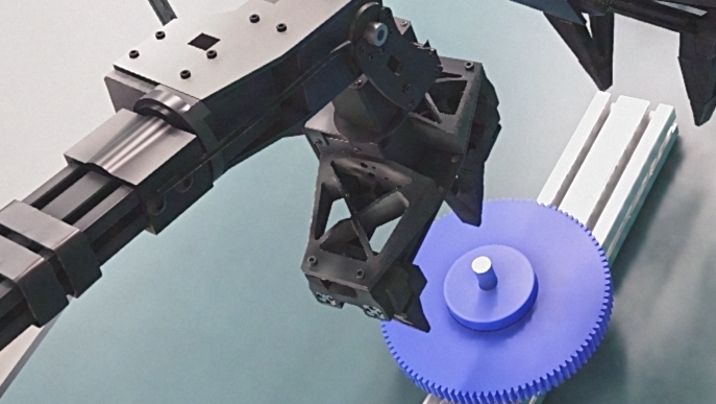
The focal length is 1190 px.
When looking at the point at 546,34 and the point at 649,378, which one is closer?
the point at 649,378

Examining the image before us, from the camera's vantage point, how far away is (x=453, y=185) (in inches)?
28.14

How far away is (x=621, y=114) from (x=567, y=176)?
0.06 metres

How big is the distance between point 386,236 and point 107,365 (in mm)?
232

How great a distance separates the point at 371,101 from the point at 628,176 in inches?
12.04

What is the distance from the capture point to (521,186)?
88.3 centimetres

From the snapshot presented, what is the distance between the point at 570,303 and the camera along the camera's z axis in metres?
0.75

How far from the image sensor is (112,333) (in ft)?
3.02

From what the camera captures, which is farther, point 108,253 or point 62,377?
point 62,377

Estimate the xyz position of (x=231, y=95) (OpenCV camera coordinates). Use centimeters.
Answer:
(-5.2, -4.4, 49.1)

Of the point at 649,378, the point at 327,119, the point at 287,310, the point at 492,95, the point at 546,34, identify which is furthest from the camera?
the point at 546,34

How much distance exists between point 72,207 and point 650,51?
591 mm

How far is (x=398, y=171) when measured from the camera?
1.979 feet

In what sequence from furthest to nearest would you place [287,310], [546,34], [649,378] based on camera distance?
[546,34] → [287,310] → [649,378]

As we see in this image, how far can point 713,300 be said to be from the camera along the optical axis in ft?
2.54

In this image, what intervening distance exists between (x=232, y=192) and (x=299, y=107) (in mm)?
453

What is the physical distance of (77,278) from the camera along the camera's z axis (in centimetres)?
44.3

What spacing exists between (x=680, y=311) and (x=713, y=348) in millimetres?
35

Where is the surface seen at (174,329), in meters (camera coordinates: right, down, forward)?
(-0.139, 0.096, 0.903)

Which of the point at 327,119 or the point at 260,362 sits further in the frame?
the point at 260,362

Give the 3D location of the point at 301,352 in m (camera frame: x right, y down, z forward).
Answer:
(-0.040, 0.107, 0.853)

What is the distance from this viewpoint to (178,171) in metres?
0.47

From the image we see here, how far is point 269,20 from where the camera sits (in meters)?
0.52
